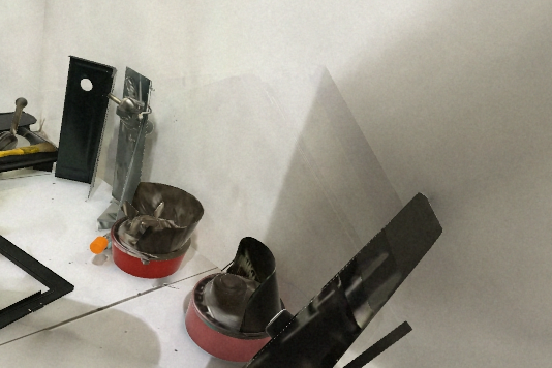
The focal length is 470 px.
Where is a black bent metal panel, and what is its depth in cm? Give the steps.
Location: (75, 156)
Edge pixels: (69, 179), (93, 61)
Size in pixels = √((93 − 69)² + (179 − 61)²) = 120 px
Real size ≈ 24.2 cm
Depth = focal length × real size / size in pixels = 470 × 24.2 / 120 = 94.8 cm
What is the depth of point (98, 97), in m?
0.893
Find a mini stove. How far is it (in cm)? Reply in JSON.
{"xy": [153, 254], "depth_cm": 71.9}
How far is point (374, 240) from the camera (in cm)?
51.2
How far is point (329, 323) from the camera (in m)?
0.503
